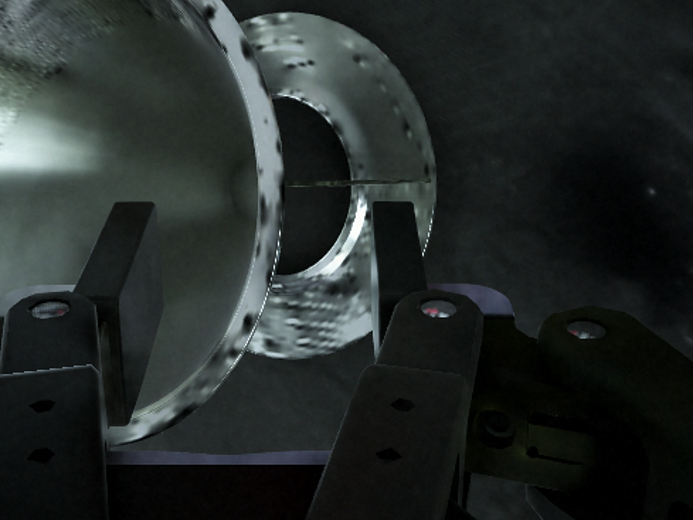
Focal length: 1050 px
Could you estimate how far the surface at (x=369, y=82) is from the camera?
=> 276mm
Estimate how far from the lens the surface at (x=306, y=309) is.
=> 291mm
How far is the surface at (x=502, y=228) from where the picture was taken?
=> 263mm
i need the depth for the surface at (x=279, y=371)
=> 300mm
